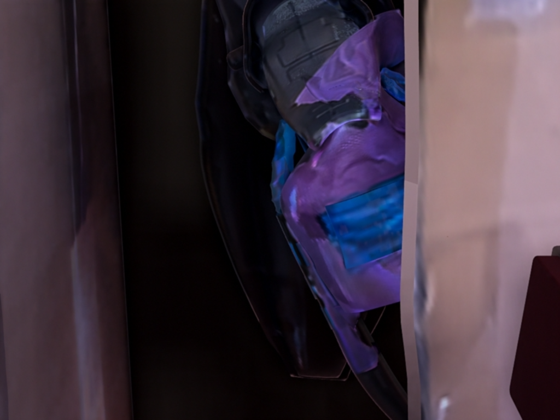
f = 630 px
ok so the surface at x=398, y=418 and the surface at x=429, y=248, which one is further away from the camera in this shot surface at x=398, y=418
Is it the case that the surface at x=22, y=48 is closer to the camera than the surface at x=147, y=252? Yes.
What is the Euclidean distance between the surface at x=22, y=48 and the surface at x=429, y=248 in m? No need to be exact. Digits only. 0.12
